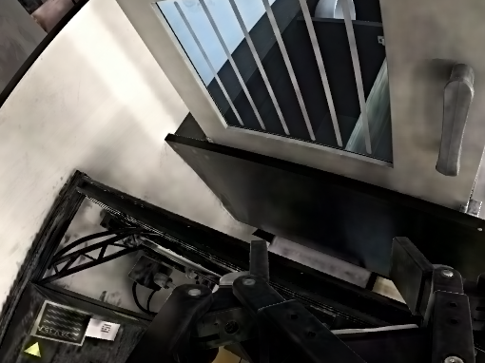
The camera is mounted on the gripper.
**Question:** After a 190 mm push forward along its pointing axis, is the end effector still shy of the toy oven door at (229,9)? (Y/N)
**Answer:** N

**Question:** Should the gripper go up or down in the onboard camera view so it's aimed squarely at the toy oven door at (229,9)? Reply in plain English.
**Answer:** To aim directly at the toy oven door at (229,9), the end effector must shift, in its own camera frame, up.

**Question:** What move in the plane at right angles to the fingers makes the tool tip face the point at (339,285) head-on? Reply in plain English.
**Answer:** For the TCP to aim directly at the point at (339,285), the required in-plane correction is 20 mm right and 47 mm down.

**Question:** How much lateral travel brings the tool tip in line with the toy oven door at (229,9)? Reply in plain English.
**Answer:** The lateral offset of the toy oven door at (229,9) from the gripper fingertips is 58 mm left.

**Question:** How far should the end effector advance along its axis to be level with the point at (159,279)? Reply in plain English.
**Answer:** Measured along the approach axis, the fingertips are short of the point at (159,279) by 301 mm.

**Question:** Is it an upward or downward move in the gripper's image to point at the point at (159,279)? Reply in plain English.
**Answer:** Judging by the wrist camera, the tool tip reaches alignment with the point at (159,279) by moving down.

